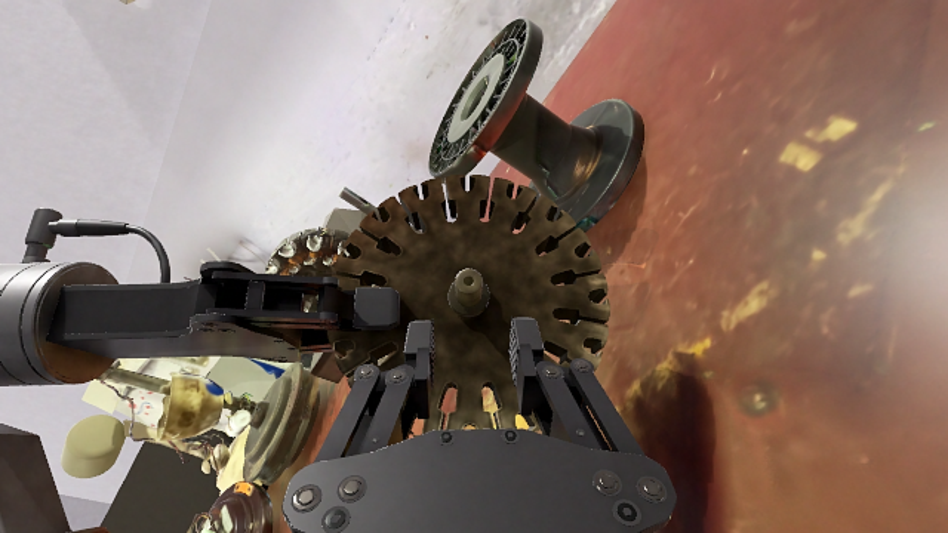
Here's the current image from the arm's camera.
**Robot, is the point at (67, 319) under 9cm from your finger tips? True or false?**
False.

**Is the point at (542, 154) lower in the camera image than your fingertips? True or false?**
False.

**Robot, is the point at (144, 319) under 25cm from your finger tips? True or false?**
True.

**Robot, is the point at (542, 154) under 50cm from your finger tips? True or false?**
True.

